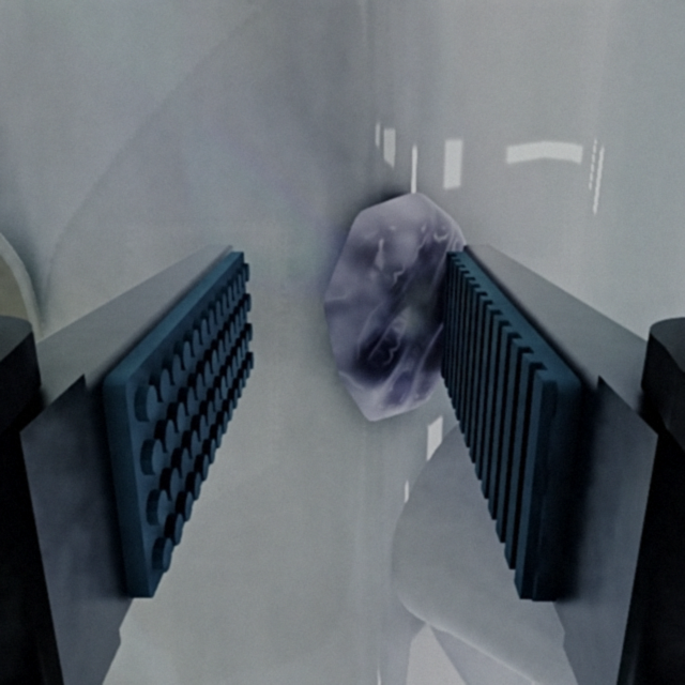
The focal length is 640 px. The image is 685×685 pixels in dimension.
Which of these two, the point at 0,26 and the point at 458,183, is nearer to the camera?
the point at 458,183

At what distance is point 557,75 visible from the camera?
0.431 ft

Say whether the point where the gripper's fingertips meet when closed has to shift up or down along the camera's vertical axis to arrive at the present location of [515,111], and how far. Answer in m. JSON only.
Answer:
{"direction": "up", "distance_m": 0.040}

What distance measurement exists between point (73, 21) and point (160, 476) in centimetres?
11.6

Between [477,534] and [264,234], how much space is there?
70mm

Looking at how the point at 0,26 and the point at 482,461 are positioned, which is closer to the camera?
the point at 482,461

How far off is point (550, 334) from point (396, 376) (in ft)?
0.16

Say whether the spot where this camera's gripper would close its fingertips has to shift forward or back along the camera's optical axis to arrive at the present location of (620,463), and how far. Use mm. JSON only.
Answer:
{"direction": "back", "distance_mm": 66}

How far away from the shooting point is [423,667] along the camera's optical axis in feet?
0.50

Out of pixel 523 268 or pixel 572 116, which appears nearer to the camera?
pixel 523 268

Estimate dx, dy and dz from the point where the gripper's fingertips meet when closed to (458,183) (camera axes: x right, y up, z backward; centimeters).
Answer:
(2.0, 2.4, -0.7)

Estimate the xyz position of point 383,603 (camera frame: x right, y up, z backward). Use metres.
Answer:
(0.009, -0.056, -0.138)

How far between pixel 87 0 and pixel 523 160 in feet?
0.31

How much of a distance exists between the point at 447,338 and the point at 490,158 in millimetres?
39

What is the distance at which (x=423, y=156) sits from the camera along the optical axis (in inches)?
4.32

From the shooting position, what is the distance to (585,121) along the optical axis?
143mm

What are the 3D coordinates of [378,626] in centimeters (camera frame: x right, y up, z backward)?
(0.8, -6.2, -14.0)

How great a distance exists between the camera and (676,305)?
163 millimetres

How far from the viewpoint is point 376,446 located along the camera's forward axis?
0.13 meters

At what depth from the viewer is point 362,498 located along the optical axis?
0.13 m

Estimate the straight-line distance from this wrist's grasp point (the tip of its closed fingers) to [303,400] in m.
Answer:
0.03

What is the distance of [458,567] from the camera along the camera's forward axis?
4.84 inches

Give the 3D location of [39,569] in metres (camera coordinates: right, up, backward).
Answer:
(-0.020, -0.015, -0.043)

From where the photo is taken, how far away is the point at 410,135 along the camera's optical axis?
10.7 cm

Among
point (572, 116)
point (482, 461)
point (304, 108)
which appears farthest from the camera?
point (572, 116)

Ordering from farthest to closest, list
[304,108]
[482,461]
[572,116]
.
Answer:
[572,116]
[304,108]
[482,461]
